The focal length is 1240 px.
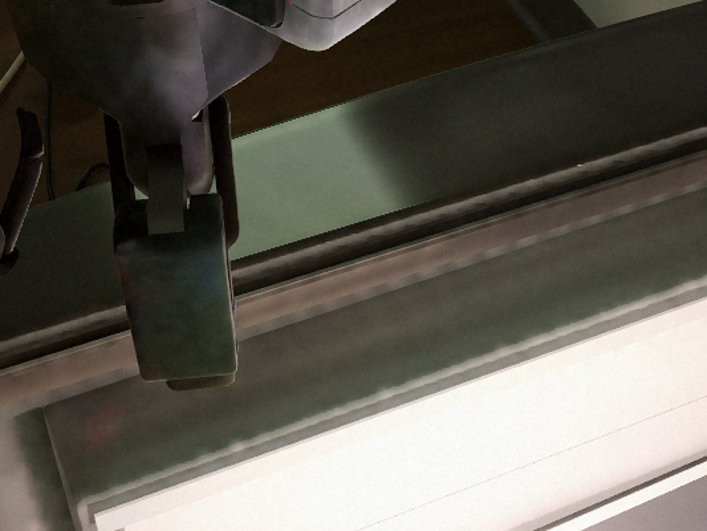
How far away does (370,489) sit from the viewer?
63.7 centimetres

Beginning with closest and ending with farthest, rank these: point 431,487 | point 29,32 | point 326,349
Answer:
point 29,32
point 326,349
point 431,487

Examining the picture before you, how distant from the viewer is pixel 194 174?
329 mm

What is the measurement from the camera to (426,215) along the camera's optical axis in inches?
19.98

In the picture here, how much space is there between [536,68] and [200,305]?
0.961ft

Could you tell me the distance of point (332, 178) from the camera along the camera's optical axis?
0.52m

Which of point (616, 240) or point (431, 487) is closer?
point (616, 240)

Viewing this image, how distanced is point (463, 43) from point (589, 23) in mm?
202

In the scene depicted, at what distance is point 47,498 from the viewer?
0.53 meters

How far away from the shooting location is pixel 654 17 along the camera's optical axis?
0.60m

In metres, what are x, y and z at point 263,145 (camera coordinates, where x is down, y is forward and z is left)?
(-0.051, 0.529, 0.039)

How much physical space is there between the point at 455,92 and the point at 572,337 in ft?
0.40

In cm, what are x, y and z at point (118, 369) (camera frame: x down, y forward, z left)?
(4.1, 49.3, 9.3)

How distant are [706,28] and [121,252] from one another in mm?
382

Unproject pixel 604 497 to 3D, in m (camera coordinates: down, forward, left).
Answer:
(0.143, 0.765, -0.155)

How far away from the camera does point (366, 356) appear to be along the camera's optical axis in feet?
1.67

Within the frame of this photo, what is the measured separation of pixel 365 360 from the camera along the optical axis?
0.51 m

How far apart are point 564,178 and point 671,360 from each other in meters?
0.19

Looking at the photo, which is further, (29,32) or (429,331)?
(429,331)

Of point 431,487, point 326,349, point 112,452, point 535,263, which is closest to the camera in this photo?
point 112,452

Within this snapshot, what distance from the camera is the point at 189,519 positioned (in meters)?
0.58

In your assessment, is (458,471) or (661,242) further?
(458,471)

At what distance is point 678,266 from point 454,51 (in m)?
1.26
